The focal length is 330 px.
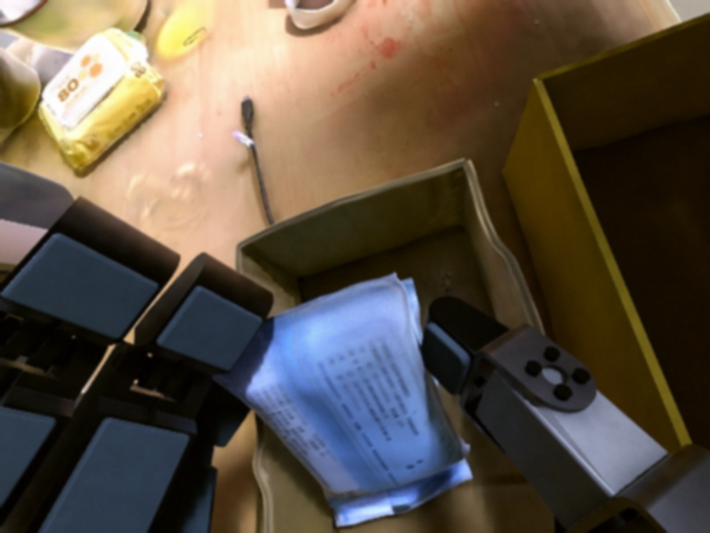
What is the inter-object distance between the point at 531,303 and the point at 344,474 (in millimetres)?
107

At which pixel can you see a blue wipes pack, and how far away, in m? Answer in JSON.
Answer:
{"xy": [341, 376], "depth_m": 0.111}

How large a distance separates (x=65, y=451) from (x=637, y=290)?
0.822ft

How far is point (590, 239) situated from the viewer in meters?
0.125

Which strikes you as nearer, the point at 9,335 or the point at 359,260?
the point at 9,335

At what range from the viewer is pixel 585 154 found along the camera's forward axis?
0.205 meters

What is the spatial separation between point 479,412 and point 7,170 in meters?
0.413

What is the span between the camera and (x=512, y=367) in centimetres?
8.8

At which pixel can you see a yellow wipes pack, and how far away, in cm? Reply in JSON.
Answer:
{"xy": [99, 111], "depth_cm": 33.0}

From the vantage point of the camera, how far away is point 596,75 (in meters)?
0.144

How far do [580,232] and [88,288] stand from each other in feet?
0.531

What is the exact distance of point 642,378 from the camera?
0.112 meters

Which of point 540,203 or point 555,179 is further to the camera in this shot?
point 540,203

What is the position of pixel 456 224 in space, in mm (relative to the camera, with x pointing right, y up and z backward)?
(67, 28, -215)

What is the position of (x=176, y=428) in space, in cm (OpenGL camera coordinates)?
(-4.9, -4.5, -9.0)

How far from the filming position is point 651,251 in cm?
18.3

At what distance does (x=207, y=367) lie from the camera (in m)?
0.095

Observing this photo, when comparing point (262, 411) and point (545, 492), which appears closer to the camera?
point (545, 492)

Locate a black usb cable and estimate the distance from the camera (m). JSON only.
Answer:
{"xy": [247, 102], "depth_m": 0.304}

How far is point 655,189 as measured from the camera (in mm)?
191
